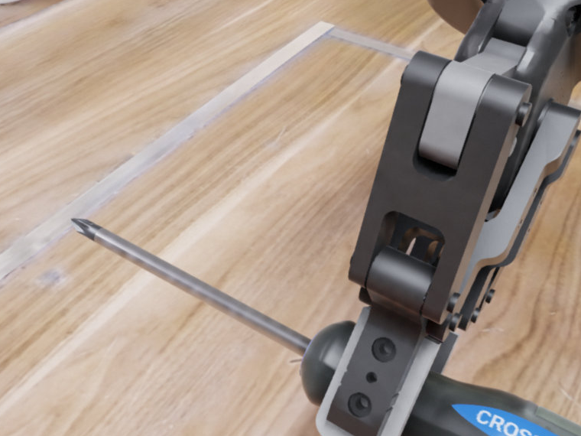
In three-dimensional space, how far apart are the spot at pixel 316,262 and the spot at pixel 298,266?
1.3 centimetres
Give the depth of the spot at pixel 565,141 relative to the camera.
18.1 centimetres
Please determine how far apart the spot at pixel 571,217 and the spot at pixel 570,82 are.
33.5 centimetres
Distance from the spot at pixel 565,141 to the spot at pixel 380,121?
42.9 centimetres
